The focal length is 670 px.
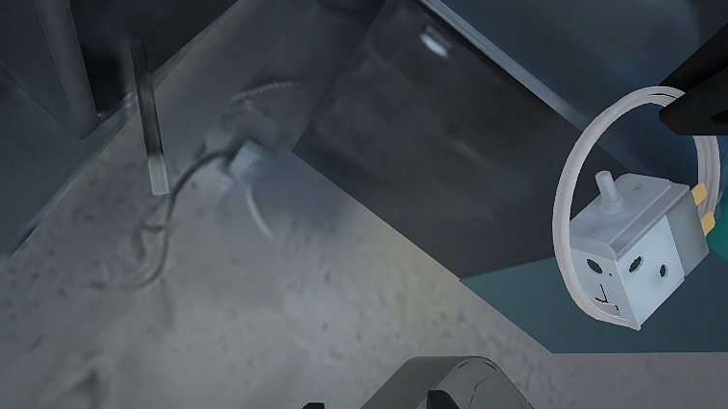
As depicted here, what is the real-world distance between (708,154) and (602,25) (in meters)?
0.520

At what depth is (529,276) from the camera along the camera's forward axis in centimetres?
101.0

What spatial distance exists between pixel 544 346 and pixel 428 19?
2.478ft

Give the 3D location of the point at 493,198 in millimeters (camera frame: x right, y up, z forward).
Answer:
(169, 8, 878)

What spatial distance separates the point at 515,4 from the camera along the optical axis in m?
0.688

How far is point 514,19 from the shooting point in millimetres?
683

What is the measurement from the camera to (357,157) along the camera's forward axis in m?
1.017

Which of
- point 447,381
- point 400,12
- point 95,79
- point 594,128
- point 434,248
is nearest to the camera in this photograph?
point 594,128

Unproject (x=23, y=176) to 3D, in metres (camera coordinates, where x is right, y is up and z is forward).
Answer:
(-0.154, 0.013, 0.303)

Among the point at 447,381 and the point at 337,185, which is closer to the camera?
the point at 447,381

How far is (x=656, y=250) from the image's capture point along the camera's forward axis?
0.223m

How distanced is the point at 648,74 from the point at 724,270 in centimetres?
22.5

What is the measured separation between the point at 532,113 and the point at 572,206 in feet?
0.518

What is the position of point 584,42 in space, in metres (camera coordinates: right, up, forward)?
(0.232, 0.170, 0.704)

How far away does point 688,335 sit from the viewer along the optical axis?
87.8 centimetres

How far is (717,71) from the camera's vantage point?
0.216m

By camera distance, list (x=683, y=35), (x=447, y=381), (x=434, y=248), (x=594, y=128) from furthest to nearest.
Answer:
(x=434, y=248) → (x=447, y=381) → (x=683, y=35) → (x=594, y=128)

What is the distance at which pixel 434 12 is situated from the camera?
64.2 centimetres

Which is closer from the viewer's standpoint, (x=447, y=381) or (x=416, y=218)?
(x=447, y=381)

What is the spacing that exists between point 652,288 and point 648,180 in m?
0.037

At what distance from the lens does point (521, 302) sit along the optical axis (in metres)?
1.108

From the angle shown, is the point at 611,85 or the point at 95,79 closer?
the point at 95,79
